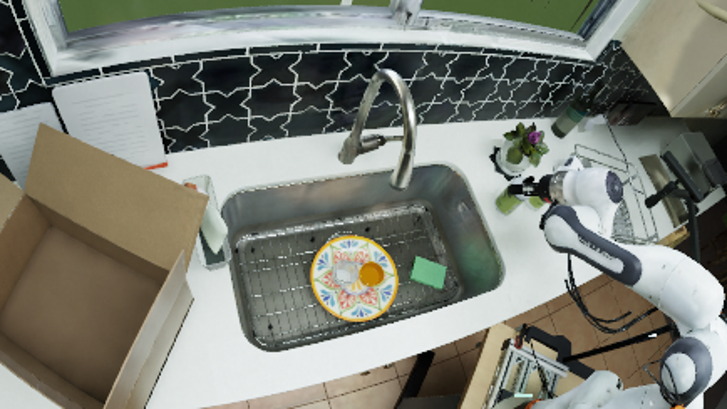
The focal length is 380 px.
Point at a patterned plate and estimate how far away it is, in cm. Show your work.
Location: (350, 297)
Edge pixels: (322, 246), (385, 309)
Apparent span = √((385 - 322)² + (309 - 246)²) = 89 px
Physical span ≈ 26.5 cm
Distance from the camera = focal length · physical span / apparent span = 380 · 26.5 / 89 = 113.1 cm
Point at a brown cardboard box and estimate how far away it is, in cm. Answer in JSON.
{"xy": [69, 269], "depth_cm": 76.4}
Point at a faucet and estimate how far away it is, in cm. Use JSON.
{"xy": [402, 171], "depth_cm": 72.2}
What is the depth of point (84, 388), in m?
0.647
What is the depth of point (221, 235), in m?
0.790
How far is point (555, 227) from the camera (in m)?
0.681
